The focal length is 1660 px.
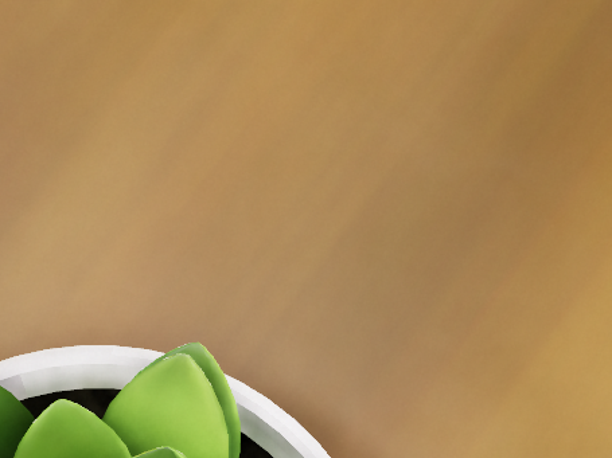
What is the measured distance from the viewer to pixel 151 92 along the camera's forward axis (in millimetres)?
218

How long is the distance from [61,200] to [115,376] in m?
0.053

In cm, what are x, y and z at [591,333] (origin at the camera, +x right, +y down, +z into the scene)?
(3.6, 1.3, 21.2)

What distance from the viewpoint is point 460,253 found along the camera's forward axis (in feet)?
0.702

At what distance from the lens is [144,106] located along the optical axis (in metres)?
0.217

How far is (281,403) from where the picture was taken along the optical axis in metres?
0.207

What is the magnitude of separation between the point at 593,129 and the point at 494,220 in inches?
0.72

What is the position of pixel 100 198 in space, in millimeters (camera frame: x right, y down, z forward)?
(-26, -4, 213)

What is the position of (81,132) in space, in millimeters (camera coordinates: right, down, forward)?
(-29, -13, 215)

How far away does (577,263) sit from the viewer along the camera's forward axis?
0.704ft

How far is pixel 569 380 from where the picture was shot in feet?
0.689

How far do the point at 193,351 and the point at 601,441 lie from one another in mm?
71

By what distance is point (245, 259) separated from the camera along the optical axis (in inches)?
8.33

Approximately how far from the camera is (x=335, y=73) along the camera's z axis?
8.66 inches

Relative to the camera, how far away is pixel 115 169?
214 millimetres
